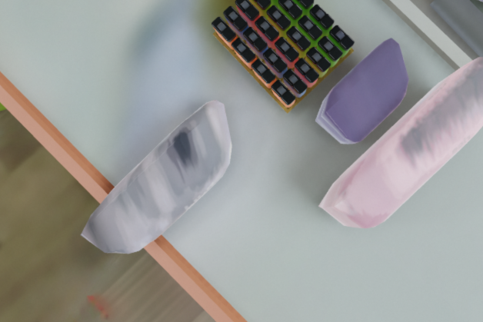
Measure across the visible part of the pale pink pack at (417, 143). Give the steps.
True size ~ 4.8 cm
Edge pixels: (396, 121), (440, 167)
Size in pixels = sqrt((440 - 396)**2 + (167 - 121)**2) = 64 px
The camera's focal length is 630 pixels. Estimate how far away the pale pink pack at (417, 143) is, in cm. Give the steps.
Distance = focal length * true size / size in pixels = 630 * 4.8 / 64 = 47.2 cm
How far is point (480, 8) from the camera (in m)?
0.53
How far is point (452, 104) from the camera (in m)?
0.46
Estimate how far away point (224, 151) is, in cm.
51.9
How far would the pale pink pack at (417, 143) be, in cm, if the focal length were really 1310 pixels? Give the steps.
Distance = focal length * true size / size in pixels = 1310 * 4.8 / 64 = 98.2 cm
